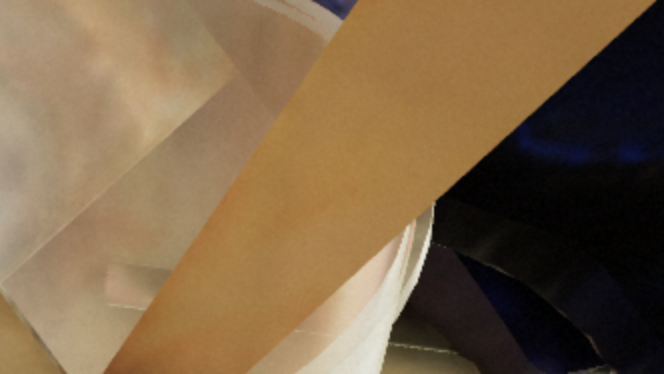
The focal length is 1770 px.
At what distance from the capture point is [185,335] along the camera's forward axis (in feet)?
0.782

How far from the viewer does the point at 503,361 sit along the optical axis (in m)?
0.329

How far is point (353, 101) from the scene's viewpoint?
0.639 feet

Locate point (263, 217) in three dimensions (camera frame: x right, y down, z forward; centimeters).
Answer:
(-0.8, 0.4, 21.5)

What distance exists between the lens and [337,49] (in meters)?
0.191

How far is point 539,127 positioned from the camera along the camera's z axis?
28.3 centimetres

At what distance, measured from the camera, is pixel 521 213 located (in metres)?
0.287

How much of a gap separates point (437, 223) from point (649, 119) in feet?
0.129

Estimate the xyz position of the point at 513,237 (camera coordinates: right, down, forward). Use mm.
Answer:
(29, 8, 293)

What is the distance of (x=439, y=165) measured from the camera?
0.195 metres

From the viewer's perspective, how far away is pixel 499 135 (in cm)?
18.8

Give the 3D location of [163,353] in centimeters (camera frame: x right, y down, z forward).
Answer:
(-2.3, 2.3, 24.4)

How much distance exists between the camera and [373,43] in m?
0.188
